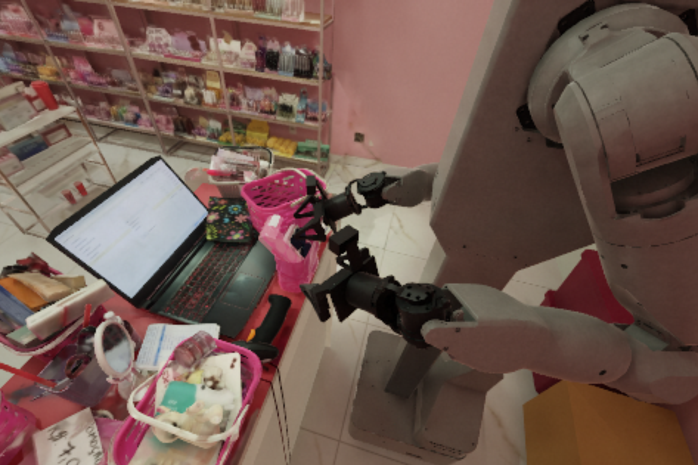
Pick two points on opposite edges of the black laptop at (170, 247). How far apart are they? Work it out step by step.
Actual span ≈ 45.3 cm
Edge pixels: (98, 194), (253, 310)
Apparent span = √((253 - 98)² + (310 - 194)²) = 194 px
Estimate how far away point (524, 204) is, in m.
0.560
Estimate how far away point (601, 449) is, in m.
1.179
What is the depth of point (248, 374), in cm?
54.9
